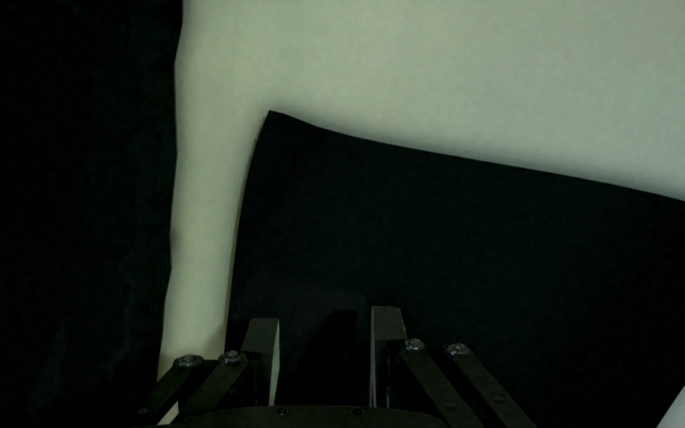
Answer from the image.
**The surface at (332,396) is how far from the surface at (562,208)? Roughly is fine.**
10 cm.

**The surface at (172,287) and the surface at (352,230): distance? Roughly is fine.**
6 cm.

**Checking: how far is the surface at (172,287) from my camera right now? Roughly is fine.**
25 cm.

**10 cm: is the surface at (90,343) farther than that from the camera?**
Yes.

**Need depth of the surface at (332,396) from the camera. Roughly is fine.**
27 cm.

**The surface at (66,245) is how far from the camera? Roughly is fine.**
24 cm.

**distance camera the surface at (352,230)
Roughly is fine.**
23 cm.

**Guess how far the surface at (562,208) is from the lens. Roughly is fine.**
23 cm.

